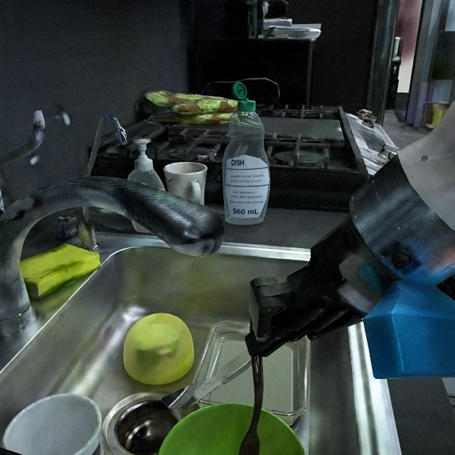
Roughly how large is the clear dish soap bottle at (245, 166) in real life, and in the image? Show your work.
Actual size ≈ 25.1 cm
Edge pixels: (242, 84), (248, 225)
Size in the image = √((248 - 242)² + (225 - 84)²) = 141 px
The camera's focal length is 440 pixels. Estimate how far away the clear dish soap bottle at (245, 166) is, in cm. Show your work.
Distance = focal length · actual size / size in the image = 440 · 25.1 / 141 = 78.3 cm
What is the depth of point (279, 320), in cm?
38.1
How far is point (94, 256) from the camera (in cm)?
64.6
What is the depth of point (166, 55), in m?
1.391
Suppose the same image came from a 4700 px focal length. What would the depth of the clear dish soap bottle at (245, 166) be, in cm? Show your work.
Distance = focal length · actual size / size in the image = 4700 · 25.1 / 141 = 836.7 cm
